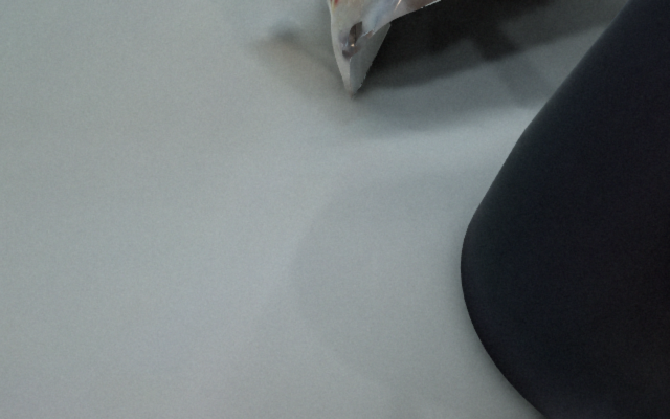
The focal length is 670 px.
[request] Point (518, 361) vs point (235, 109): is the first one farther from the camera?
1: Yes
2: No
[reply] 2: No
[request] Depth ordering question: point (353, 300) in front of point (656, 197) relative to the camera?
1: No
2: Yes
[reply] 1: No
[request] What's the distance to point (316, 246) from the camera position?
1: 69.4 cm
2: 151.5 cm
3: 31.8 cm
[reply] 3: 31.8 cm
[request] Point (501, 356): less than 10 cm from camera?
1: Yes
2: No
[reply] 2: No
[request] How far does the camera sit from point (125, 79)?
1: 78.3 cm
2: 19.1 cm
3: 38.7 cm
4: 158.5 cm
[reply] 3: 38.7 cm
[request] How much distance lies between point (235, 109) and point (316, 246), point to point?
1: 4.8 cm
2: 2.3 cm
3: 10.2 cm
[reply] 3: 10.2 cm
